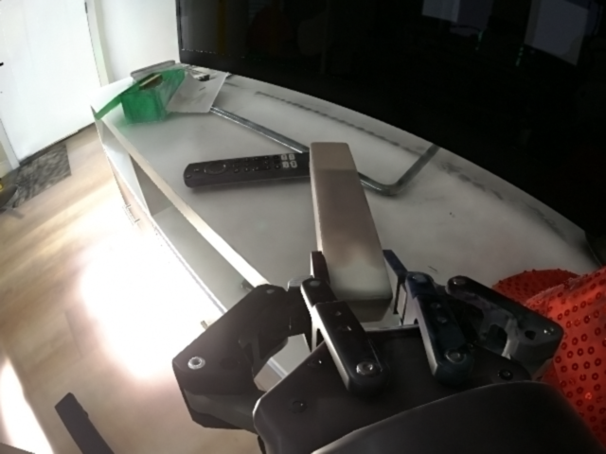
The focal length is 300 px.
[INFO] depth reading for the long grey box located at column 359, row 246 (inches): 6.4
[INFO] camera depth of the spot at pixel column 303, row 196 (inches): 12.0
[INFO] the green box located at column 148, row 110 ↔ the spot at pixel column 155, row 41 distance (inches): 45.1
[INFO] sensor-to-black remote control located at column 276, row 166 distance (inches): 12.3
